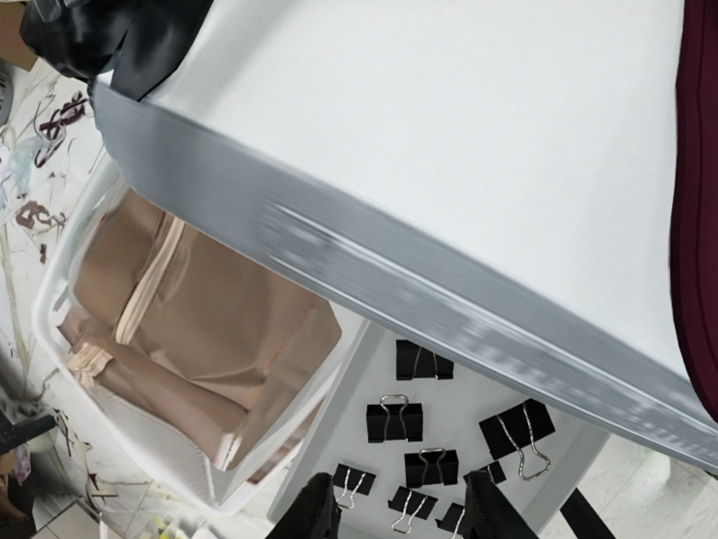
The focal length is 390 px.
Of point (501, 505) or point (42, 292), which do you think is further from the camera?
point (42, 292)

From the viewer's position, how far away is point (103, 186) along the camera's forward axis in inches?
10.29

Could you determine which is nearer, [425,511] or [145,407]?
[425,511]

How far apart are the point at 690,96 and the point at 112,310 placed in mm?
339

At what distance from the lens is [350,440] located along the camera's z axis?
6.83 inches

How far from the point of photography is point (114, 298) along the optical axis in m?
0.243

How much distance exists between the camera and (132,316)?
0.250m

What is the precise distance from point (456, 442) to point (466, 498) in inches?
3.57

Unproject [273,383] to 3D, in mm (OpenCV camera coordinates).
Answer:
(-70, 92, 300)

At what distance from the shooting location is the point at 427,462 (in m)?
0.158

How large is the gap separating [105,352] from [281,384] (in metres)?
0.154

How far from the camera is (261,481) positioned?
25.6 cm

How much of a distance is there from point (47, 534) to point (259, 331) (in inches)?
53.42

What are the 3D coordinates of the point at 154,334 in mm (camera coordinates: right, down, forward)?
(-152, 48, 258)

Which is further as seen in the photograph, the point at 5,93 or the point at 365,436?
the point at 5,93

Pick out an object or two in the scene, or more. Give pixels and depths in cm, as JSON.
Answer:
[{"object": "black binder clip", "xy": [397, 423], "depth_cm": 16.2}]

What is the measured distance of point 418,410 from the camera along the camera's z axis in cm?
16.4

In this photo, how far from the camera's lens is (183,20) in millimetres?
99
